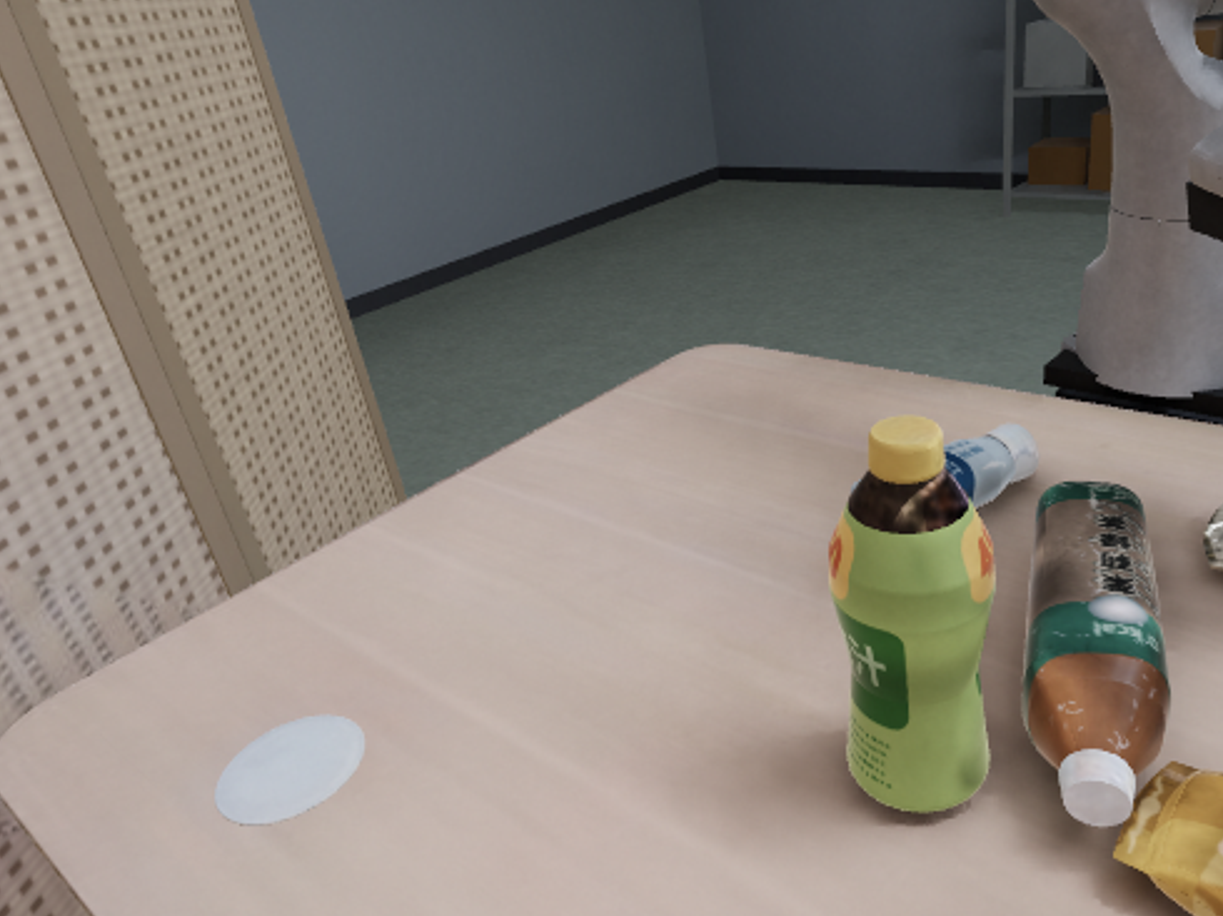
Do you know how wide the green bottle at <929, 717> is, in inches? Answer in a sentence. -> The green bottle at <929, 717> measures 2.3in across.
